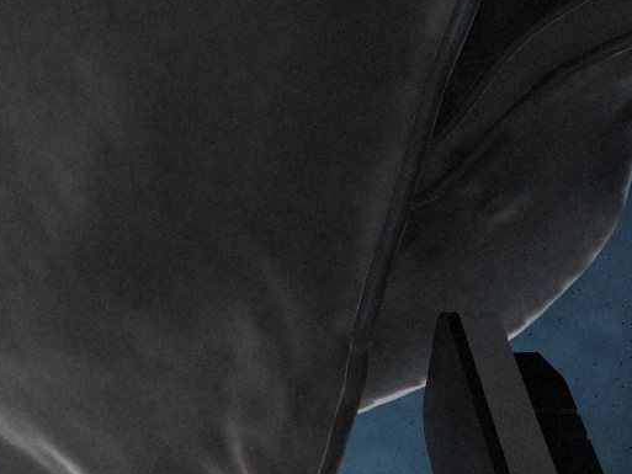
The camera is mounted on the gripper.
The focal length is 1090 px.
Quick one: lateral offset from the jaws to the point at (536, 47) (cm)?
Approximately 5.2 cm right.

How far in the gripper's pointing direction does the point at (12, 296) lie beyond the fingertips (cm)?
It's 3.8 cm.

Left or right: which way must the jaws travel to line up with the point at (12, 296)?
Left.

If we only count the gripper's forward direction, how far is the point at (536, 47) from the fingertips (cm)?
Approx. 4.7 cm.

